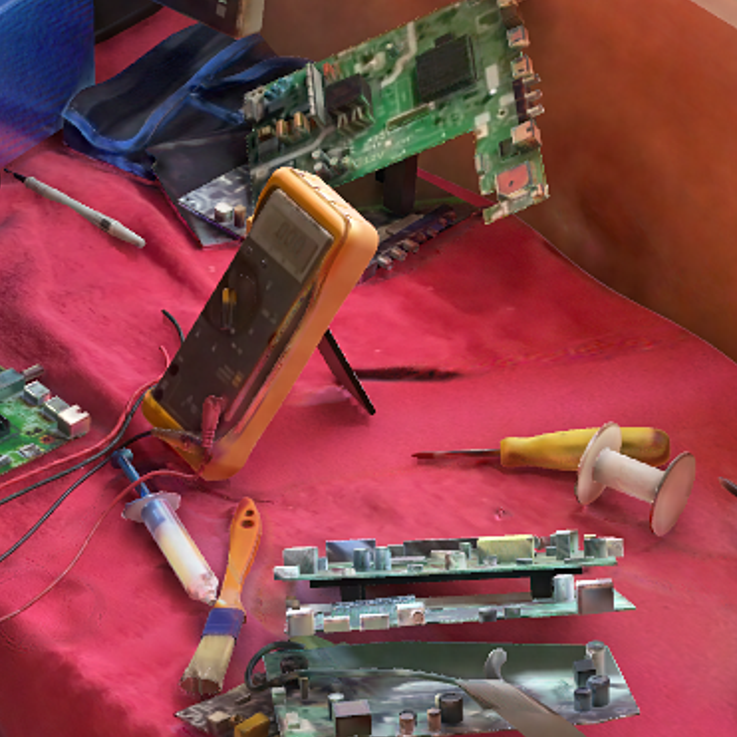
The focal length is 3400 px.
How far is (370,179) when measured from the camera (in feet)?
8.003

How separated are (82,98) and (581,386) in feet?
1.500

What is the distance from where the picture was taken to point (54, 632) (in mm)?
2032

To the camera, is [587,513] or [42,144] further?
[42,144]

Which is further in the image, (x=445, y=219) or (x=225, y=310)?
(x=445, y=219)

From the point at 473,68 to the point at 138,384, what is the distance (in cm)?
33.9

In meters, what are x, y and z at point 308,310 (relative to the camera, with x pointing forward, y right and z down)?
(2.109, -0.037, -0.036)

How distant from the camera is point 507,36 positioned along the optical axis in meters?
2.369

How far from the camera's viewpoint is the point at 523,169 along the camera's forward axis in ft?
7.495

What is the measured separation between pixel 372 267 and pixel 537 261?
12.0cm

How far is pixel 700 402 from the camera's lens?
2.242m

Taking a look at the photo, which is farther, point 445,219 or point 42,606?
point 445,219

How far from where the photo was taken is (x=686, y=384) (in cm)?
225.7

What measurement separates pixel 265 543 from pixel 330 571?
0.097 metres

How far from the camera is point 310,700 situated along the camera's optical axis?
1.895m

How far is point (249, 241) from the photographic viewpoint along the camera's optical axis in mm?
2146

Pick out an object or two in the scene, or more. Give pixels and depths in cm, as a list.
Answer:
- orange paint brush (209, 662): 198.9 cm
- syringe (173, 535): 207.6 cm
- yellow multimeter (243, 370): 212.2 cm
- yellow screwdriver (577, 442): 216.2 cm
- green circuit board (481, 86): 235.4 cm

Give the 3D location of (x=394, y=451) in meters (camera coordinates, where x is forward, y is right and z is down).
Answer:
(2.181, 0.017, 0.053)
